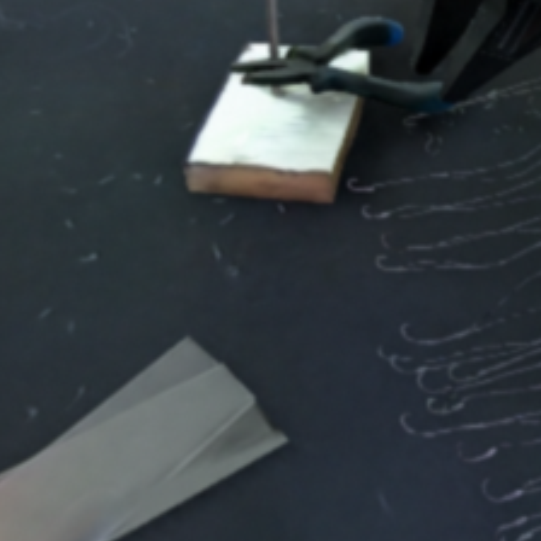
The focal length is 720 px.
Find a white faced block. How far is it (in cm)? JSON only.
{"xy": [300, 143], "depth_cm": 33.3}
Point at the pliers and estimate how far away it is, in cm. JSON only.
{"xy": [373, 88], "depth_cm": 35.4}
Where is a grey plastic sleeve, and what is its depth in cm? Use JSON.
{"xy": [148, 380], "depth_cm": 26.6}
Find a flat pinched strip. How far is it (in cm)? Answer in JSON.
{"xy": [100, 479], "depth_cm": 23.9}
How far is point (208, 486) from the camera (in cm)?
23.8
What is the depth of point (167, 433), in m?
0.251
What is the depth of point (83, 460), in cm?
24.4
